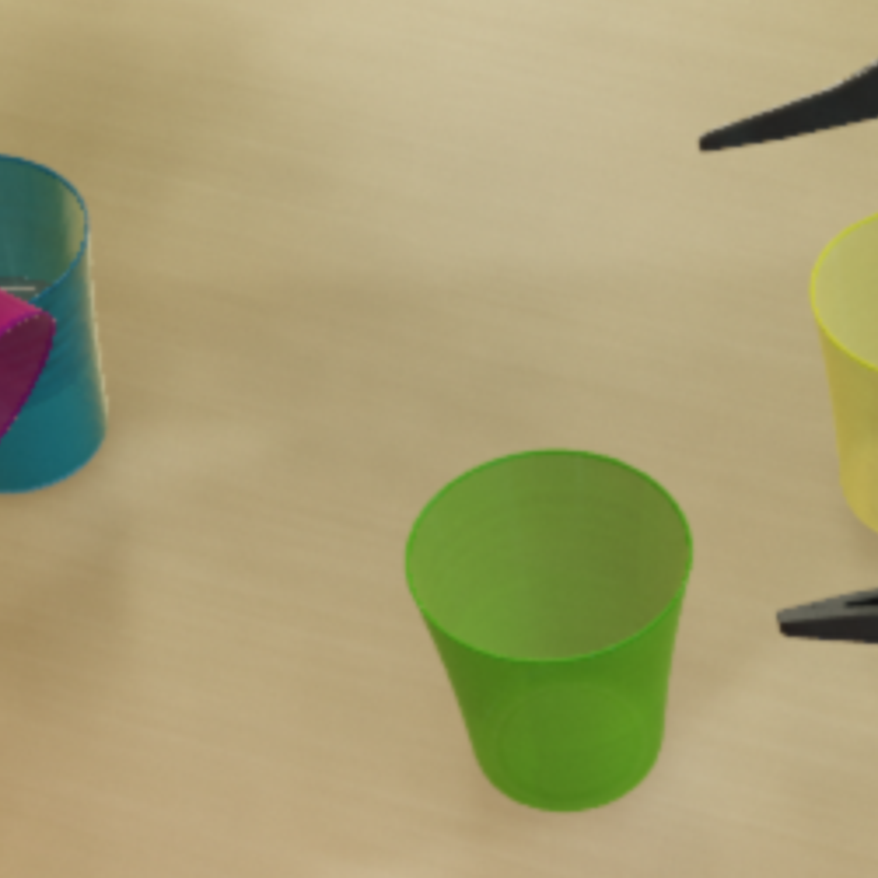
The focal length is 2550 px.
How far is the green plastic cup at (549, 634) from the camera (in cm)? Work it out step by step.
Physical size: about 10.2 cm
Endpoints: (549, 447), (549, 810)
Size in the image = 810 - 447 = 363 px
Distance from the camera = focal length * physical size / size in the image = 2550 * 10.2 / 363 = 71.7 cm
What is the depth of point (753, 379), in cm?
83.9
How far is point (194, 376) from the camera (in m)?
0.84
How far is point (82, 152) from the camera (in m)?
0.90
